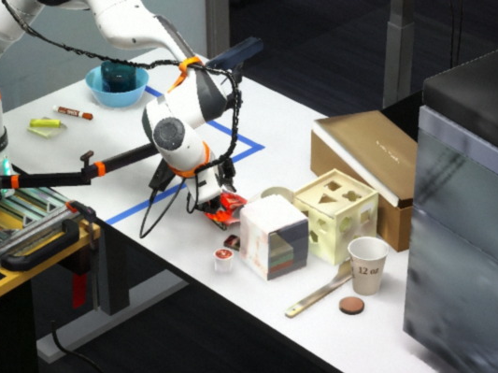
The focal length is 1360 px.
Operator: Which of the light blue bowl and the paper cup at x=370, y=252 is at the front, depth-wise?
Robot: The paper cup is closest.
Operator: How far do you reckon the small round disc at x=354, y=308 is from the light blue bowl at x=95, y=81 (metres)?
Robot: Roughly 1.20 m in a straight line.
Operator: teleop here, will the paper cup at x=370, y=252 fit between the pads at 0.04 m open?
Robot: No
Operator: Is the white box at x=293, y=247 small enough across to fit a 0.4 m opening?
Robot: Yes
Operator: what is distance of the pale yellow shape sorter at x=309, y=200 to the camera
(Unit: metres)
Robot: 3.12 m, roughly.
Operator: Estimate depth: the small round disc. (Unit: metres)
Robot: Roughly 2.98 m from the viewpoint.
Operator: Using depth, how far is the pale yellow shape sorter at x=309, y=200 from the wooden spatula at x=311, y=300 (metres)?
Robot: Close to 0.25 m.
